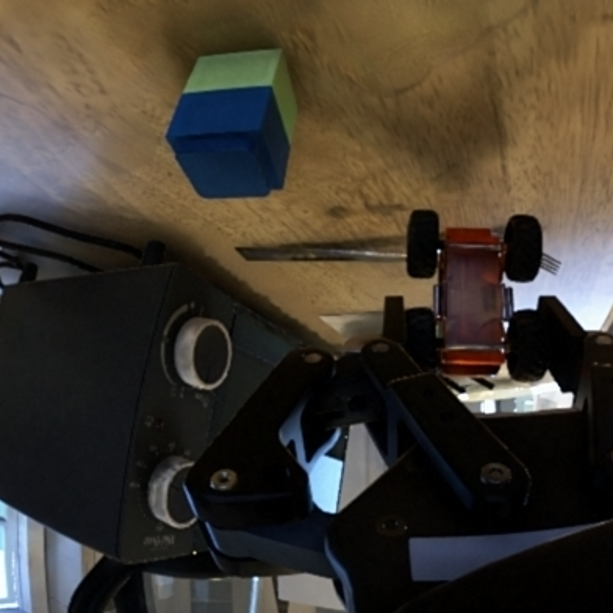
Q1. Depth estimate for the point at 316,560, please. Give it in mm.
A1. The camera's distance to the point at 316,560 comes out to 74 mm.

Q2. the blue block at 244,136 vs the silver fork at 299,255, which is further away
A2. Given the blue block at 244,136 and the silver fork at 299,255, the farther one from the lens is the silver fork.

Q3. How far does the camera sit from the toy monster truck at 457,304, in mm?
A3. The estimated depth of the toy monster truck at 457,304 from the camera is 170 mm.

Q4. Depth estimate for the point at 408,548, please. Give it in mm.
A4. From the viewpoint of this photo, the point at 408,548 is 64 mm away.

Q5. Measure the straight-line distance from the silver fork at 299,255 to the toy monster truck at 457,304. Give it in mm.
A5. A string stretched from the silver fork at 299,255 to the toy monster truck at 457,304 would measure 133 mm.

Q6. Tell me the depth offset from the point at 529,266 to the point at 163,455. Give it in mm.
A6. The range offset of the point at 163,455 beyond the point at 529,266 is 108 mm.

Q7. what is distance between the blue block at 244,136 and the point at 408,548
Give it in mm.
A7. The actual distance between the blue block at 244,136 and the point at 408,548 is close to 114 mm.

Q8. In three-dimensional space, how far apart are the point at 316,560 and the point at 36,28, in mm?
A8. Going straight from the point at 316,560 to the point at 36,28 covers 189 mm.

